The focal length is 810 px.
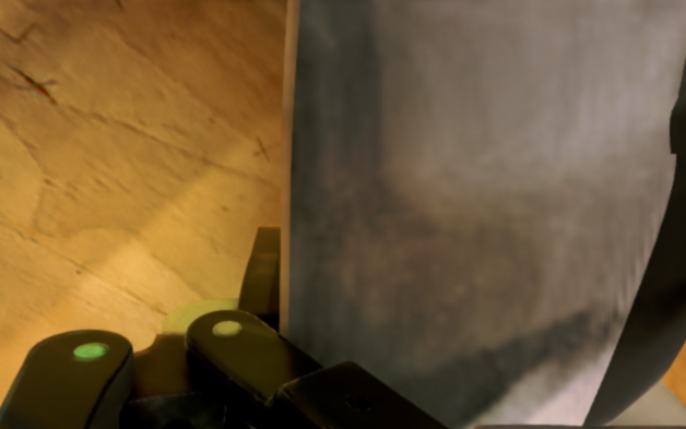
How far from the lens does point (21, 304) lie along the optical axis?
0.932 feet

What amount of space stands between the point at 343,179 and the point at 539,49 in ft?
0.102

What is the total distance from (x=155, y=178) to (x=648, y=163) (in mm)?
182

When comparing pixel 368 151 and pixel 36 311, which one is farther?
pixel 36 311

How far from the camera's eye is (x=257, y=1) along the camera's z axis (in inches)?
9.42

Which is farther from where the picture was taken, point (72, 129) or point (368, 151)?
point (72, 129)

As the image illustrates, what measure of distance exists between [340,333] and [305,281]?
1.0cm

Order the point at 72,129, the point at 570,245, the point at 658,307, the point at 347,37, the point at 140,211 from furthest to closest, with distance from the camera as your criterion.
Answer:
the point at 140,211, the point at 72,129, the point at 658,307, the point at 570,245, the point at 347,37

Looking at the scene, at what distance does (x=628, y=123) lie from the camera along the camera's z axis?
11.7 centimetres

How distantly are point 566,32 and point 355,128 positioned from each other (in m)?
0.032

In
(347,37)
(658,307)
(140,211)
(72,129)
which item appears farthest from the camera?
(140,211)

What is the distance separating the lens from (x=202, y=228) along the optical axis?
285 millimetres

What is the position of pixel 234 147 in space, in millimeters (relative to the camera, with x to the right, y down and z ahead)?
(-36, -22, 268)

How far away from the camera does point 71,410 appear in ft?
0.315

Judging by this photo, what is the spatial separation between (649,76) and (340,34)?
0.051m

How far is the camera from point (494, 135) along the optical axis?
10.5cm

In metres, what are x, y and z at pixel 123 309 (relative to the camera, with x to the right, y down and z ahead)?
(-0.081, 0.035, 0.298)

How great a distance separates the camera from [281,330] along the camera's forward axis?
0.391 ft

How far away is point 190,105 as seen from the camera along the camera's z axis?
254 mm

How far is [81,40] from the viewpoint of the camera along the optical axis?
0.762 feet

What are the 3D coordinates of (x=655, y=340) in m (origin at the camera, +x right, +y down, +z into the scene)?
(0.060, 0.024, 0.154)

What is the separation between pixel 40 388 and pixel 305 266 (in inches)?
1.43

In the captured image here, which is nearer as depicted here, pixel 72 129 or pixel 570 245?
pixel 570 245
